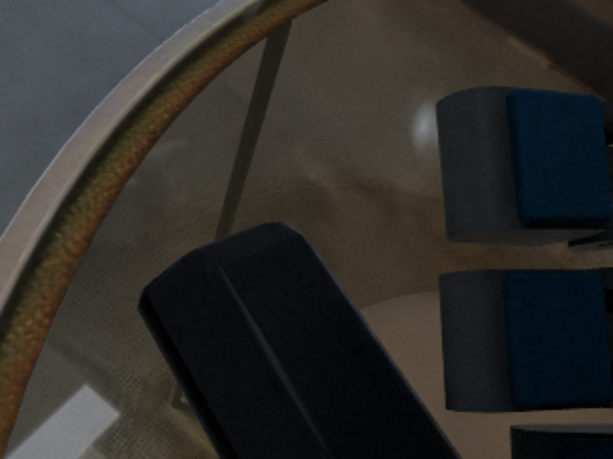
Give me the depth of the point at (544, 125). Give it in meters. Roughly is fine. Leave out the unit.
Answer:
0.10
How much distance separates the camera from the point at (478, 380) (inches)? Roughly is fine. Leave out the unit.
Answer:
4
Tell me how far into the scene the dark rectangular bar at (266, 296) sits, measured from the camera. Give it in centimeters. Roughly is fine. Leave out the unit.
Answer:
12
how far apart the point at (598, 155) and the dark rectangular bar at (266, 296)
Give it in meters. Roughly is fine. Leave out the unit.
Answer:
0.07
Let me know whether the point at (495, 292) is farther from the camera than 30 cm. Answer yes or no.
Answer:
No.
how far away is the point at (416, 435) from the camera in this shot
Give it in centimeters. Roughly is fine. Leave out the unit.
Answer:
12
